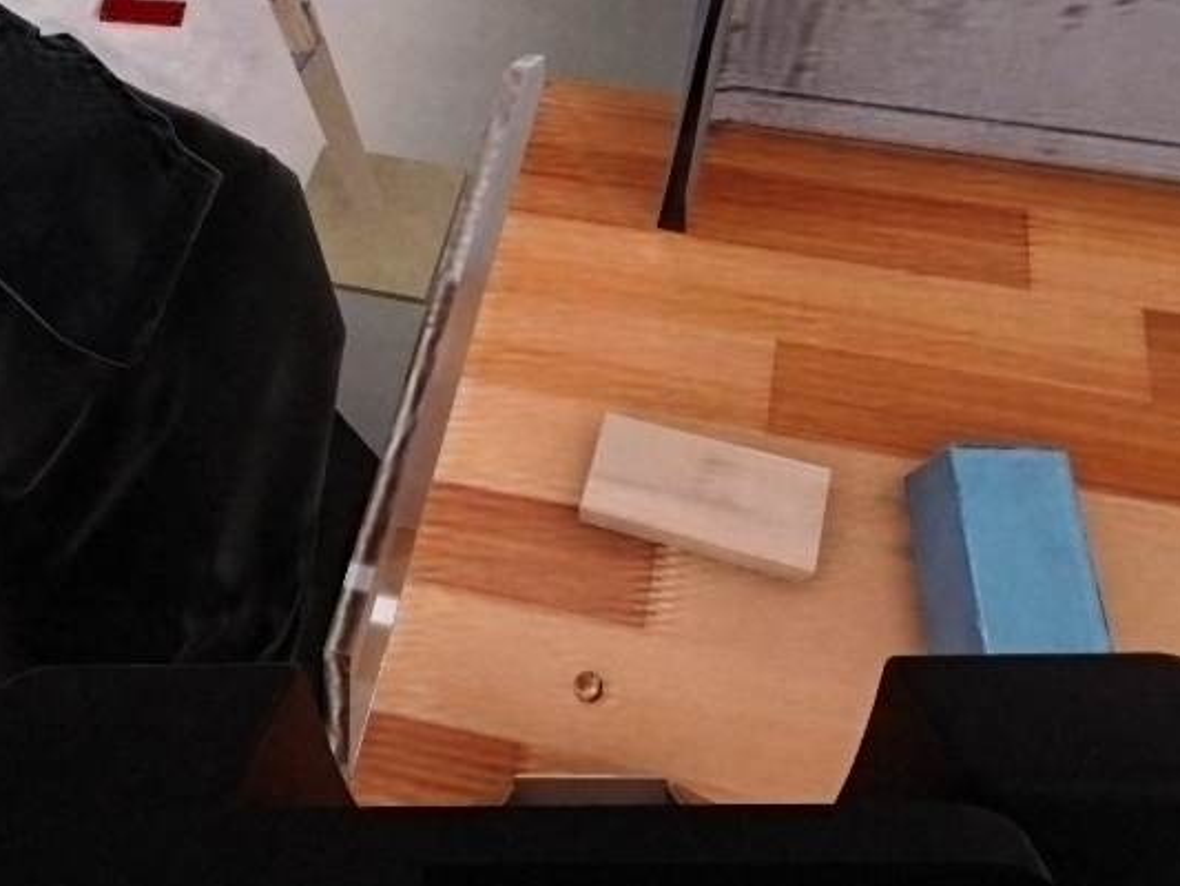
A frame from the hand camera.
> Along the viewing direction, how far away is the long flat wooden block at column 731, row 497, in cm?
Somewhere near 19.4 cm.
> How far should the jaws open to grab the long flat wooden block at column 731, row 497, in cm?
Best guess: 3.0 cm.
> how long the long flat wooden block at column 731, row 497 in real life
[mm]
It comes to about 59 mm.
